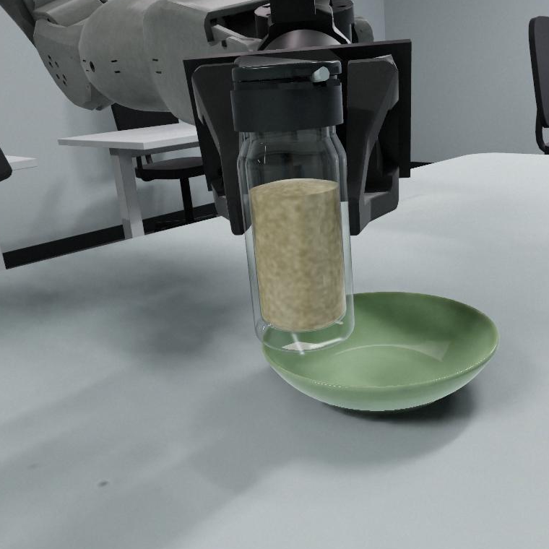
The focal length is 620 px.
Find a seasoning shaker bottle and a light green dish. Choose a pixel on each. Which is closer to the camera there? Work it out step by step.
Seasoning shaker bottle: pixel (284, 269), depth ≈ 21.2 cm
Light green dish: pixel (415, 343), depth ≈ 29.2 cm
Depths: 21.2 < 29.2
Closer to the camera: seasoning shaker bottle
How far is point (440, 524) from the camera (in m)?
0.185
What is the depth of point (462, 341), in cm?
27.7
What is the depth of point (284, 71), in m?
0.190
